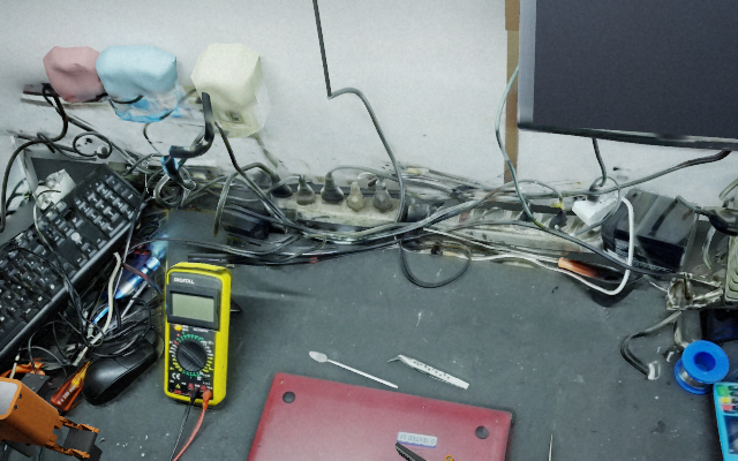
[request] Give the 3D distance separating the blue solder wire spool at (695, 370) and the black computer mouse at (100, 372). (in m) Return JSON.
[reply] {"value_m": 0.83}
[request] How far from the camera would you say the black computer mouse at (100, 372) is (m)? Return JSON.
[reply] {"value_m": 1.23}
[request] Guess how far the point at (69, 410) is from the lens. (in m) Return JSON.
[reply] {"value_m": 1.25}
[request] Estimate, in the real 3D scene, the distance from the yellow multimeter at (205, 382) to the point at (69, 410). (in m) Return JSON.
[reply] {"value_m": 0.22}
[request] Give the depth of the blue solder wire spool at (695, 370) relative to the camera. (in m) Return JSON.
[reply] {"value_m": 1.10}
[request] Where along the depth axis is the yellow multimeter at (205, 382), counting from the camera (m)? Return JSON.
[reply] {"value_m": 1.20}
